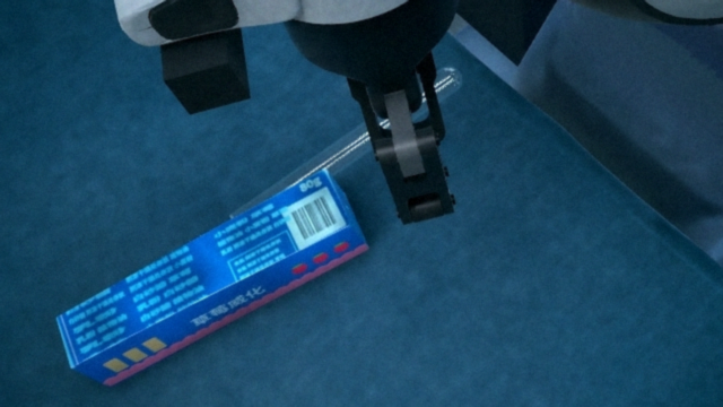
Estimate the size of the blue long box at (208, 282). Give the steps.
Real size ≈ 21.2 cm
Edges: (67, 359), (350, 206)
Apparent size = √((350 − 67)² + (359 − 206)²) = 322 px
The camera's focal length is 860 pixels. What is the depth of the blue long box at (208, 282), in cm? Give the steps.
Depth = focal length × real size ÷ apparent size = 860 × 21.2 ÷ 322 = 56.6 cm
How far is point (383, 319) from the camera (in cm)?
58.9
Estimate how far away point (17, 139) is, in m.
0.71
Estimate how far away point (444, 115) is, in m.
0.63
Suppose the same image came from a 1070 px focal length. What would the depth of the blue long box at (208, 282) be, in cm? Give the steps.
Depth = focal length × real size ÷ apparent size = 1070 × 21.2 ÷ 322 = 70.4 cm
